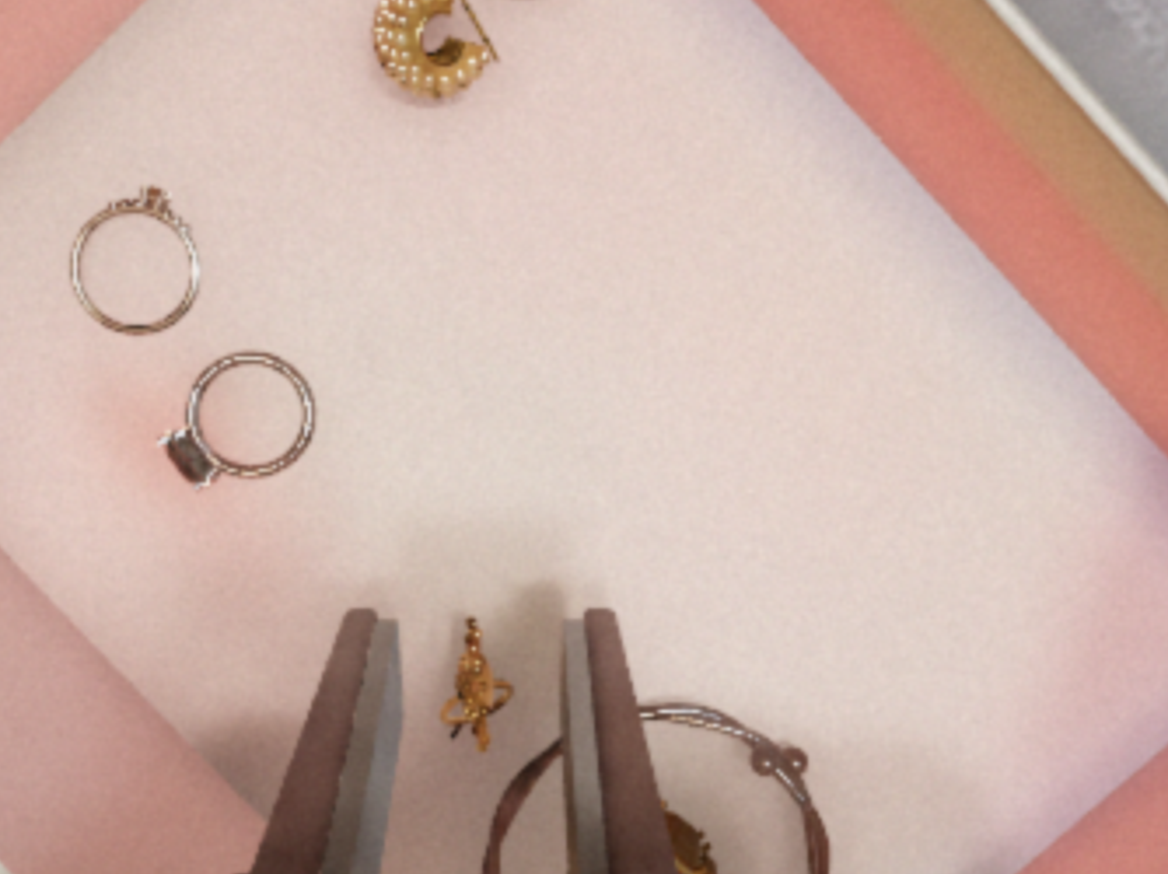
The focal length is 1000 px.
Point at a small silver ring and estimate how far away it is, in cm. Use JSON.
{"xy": [148, 194], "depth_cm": 15.5}
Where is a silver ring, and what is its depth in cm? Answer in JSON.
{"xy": [190, 449], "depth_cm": 15.4}
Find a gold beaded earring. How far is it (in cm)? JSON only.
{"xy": [396, 40], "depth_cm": 14.2}
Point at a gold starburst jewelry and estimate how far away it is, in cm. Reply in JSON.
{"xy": [480, 693], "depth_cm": 14.7}
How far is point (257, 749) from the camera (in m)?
0.163
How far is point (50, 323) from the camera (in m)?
0.160
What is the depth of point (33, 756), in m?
0.133
